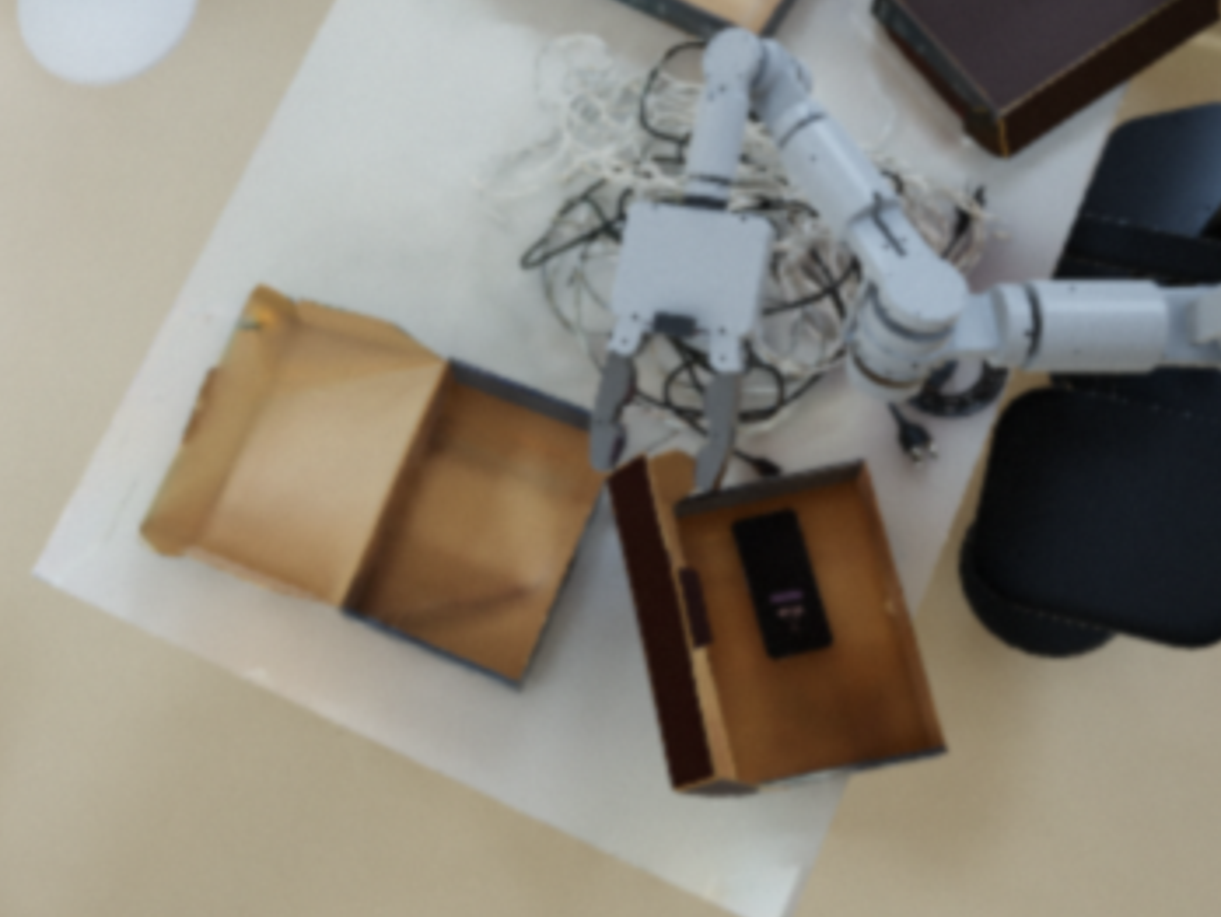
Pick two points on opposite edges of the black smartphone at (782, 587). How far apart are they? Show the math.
True span ≈ 17.0 cm
Edges: (762, 515), (802, 653)
Span in the image = √((802 − 762)² + (653 − 515)²) = 144 px
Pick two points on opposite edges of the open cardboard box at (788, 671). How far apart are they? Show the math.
True span ≈ 35.0 cm
Edges: (748, 483), (812, 783)
Span in the image = √((812 − 748)² + (783 − 483)²) = 307 px
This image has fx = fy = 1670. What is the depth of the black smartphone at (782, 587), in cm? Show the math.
Depth = focal length × true span ÷ span in the image = 1670 × 17.0 ÷ 144 = 197.2 cm
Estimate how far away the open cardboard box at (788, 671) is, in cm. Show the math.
Depth = focal length × true span ÷ span in the image = 1670 × 35.0 ÷ 307 = 190.4 cm
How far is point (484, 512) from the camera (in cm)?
207.2
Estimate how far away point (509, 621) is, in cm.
203.0
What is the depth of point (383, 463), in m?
2.035
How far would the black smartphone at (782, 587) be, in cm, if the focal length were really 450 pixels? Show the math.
Depth = focal length × true span ÷ span in the image = 450 × 17.0 ÷ 144 = 53.1 cm
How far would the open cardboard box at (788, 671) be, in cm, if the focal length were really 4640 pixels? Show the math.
Depth = focal length × true span ÷ span in the image = 4640 × 35.0 ÷ 307 = 529.0 cm
